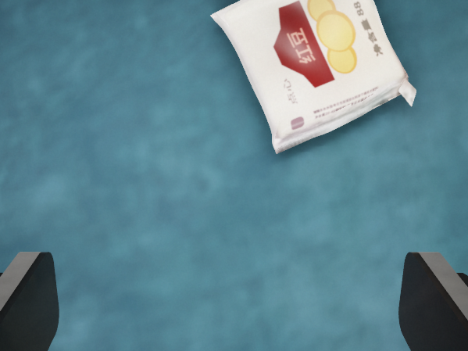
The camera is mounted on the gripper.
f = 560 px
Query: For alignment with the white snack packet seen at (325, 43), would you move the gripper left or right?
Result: The white snack packet seen at (325, 43) lies to the gripper's right.
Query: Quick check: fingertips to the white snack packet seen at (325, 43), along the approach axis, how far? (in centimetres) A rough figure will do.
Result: Counting only the direction the gripper points, the white snack packet seen at (325, 43) is ahead of the jaw tips by 21 centimetres.
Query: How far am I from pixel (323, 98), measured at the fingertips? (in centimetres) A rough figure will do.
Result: The distance separating pixel (323, 98) from the fingertips is 21 centimetres.
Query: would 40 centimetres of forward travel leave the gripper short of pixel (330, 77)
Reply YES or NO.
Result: NO
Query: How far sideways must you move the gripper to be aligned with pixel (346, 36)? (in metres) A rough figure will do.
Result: The left-right offset of pixel (346, 36) with respect to the end effector is 0.07 metres to the right.
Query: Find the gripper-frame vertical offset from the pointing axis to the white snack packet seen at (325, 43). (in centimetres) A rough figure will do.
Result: In the tool frame, the vertical correction needed to align with the white snack packet seen at (325, 43) is 4 centimetres up.
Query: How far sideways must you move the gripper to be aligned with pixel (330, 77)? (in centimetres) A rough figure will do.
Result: The left-right offset of pixel (330, 77) with respect to the end effector is 6 centimetres to the right.
